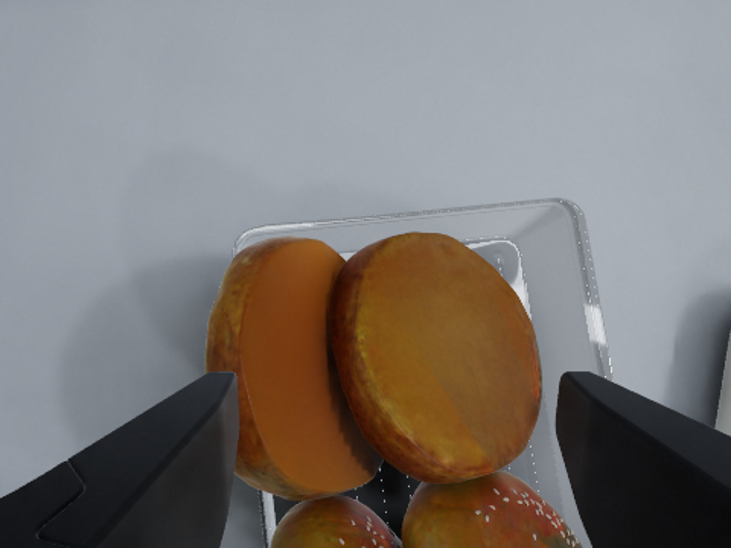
How much distance separates the camera from the brown plain bun at x=439, y=370?
26.8 cm.

Estimate the distance between the camera and point x=169, y=525.
7.7 cm.

How far is the brown plain bun at x=439, y=370 located from point x=724, y=66?
22.6 cm.

Order point x=89, y=475 and point x=361, y=328 by distance to the camera: which is closest?
Point x=89, y=475.

how far between point x=555, y=172 and point x=361, y=328
14.1 cm.

